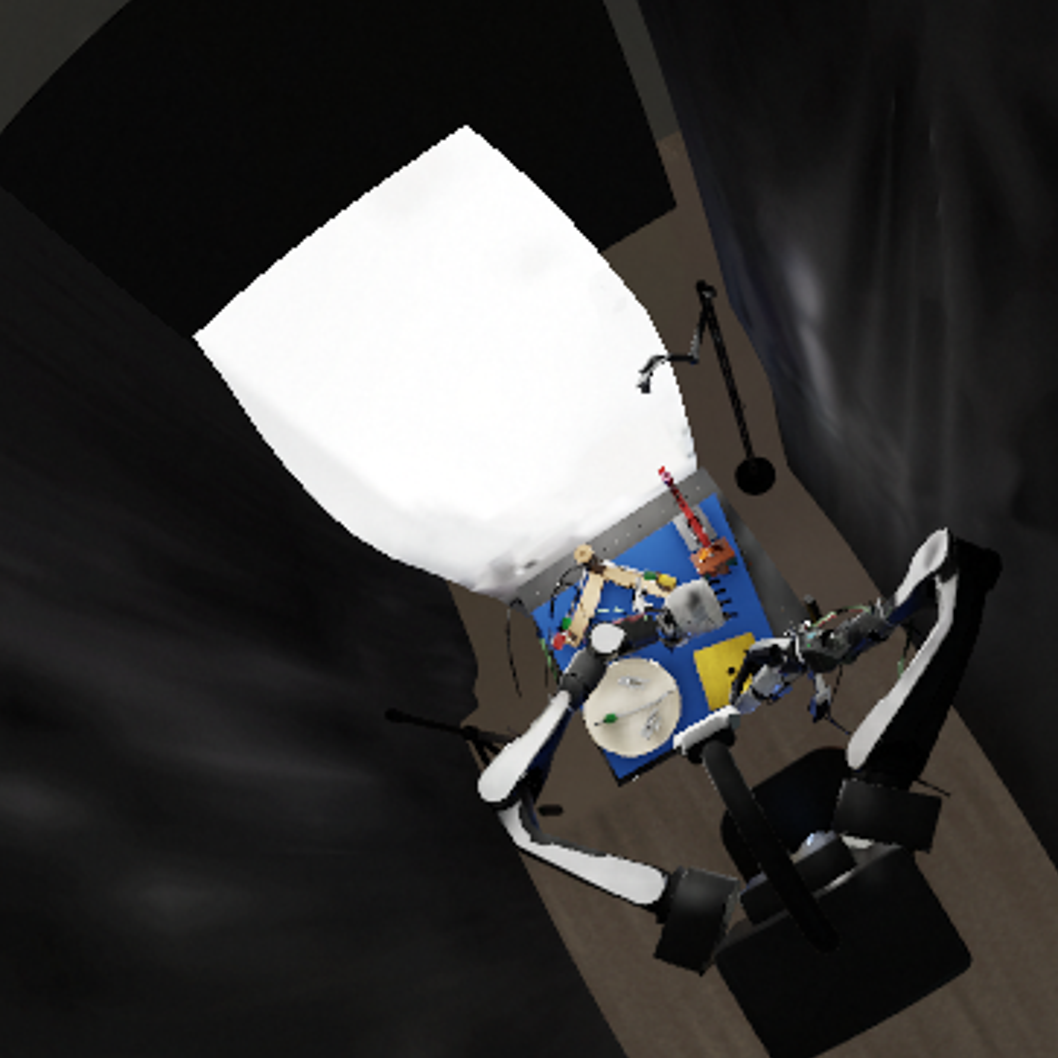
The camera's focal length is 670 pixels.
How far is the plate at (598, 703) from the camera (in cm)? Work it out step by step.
True size ≈ 19.7 cm
Edges: (609, 748), (661, 664)
Size in pixels = √((661 − 609)² + (748 − 664)²) = 99 px
Distance = focal length × true size ÷ size in pixels = 670 × 19.7 ÷ 99 = 133.3 cm
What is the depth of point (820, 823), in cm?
154.3
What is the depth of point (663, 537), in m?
1.421
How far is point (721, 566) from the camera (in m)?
1.296
